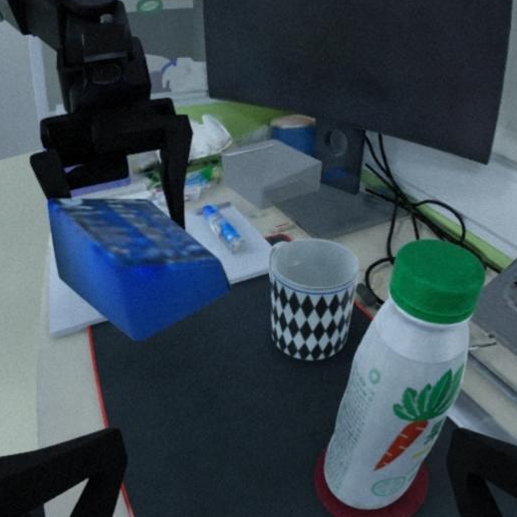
### How far above or below the gripper's pointing line does the blue small box at pixel (x=93, y=244) sit in the in-hand camera in cm? Answer in a sentence.
The up/down move of the end effector in its own frame that lines it up with the blue small box at pixel (x=93, y=244) is 4.8 cm up.

### Which direction and how far sideways to align the fingertips with the blue small box at pixel (x=93, y=244) in cm? Answer in a sentence.
Lining my fingers up with the blue small box at pixel (x=93, y=244) takes a sideways move of 10.0 cm left.

### Is the gripper pointing at the white bottle at pixel (x=372, y=419) tightly enough, meaning within 3 cm?
No.

### depth of the white bottle at pixel (x=372, y=419)
In cm, please. Answer in a sentence.
The white bottle at pixel (x=372, y=419) appears at a camera distance of 16.7 cm.

### Tell me how to nudge the arm so it's aiming right at the spot at pixel (x=235, y=488). In cm, please. Answer in a sentence.
Centering the claw on the spot at pixel (x=235, y=488) means moving it 3.8 cm left and 13.8 cm down.

### I need to know whether the spot at pixel (x=246, y=384) is less than 20 cm from the hand's fingertips.
No.

### What left-right shift would put the TCP in line with the spot at pixel (x=294, y=308) in cm? Answer in a sentence.
In the left-right direction, the spot at pixel (x=294, y=308) is displaced from the claw by 0.5 cm right.

